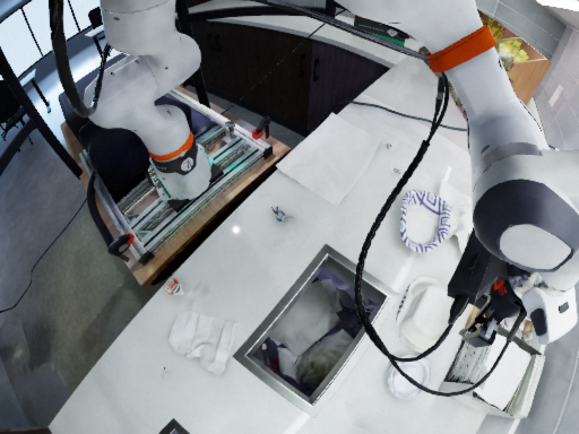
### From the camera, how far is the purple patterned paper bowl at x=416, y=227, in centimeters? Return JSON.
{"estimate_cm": 52.5}

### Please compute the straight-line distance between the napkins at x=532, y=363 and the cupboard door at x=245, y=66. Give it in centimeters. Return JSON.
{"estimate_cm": 212.4}

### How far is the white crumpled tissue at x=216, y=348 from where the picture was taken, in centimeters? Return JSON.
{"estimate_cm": 39.2}

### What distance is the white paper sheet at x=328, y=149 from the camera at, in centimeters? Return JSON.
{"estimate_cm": 63.6}

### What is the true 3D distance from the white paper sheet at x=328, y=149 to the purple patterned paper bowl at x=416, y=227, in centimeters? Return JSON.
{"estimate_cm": 29.9}

